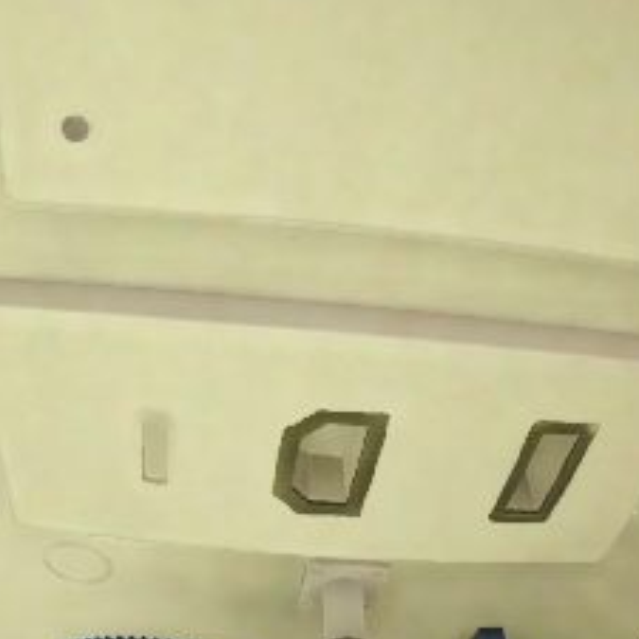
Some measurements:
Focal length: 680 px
What's the z-distance of the spot at pixel <350, 134> from the camera? 7.5 cm.
What depth does the camera see the spot at pixel <384, 12> at? 6.8 cm.
Give the depth of the spot at pixel <129, 384> relative to the camera. 9.4 cm.
How far off is the spot at pixel <197, 237> from whoever took this picture? 9.1 cm.
How far away does the spot at pixel <538, 222> sit from the point where this was shot? 8.3 cm.
Estimate how far from the lens the spot at pixel <606, 194> is. 8.1 cm.
Give the depth of the spot at pixel <342, 140> relative to the camera. 7.6 cm.
